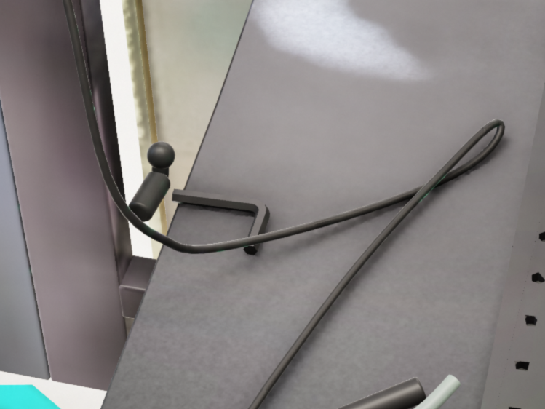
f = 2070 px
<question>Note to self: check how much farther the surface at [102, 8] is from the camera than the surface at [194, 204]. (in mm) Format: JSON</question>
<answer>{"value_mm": 1225}</answer>
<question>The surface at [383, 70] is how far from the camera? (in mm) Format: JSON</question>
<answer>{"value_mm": 1007}</answer>
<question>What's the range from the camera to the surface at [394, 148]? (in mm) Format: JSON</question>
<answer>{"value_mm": 967}</answer>
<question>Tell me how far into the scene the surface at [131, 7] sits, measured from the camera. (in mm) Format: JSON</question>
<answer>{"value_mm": 1646}</answer>
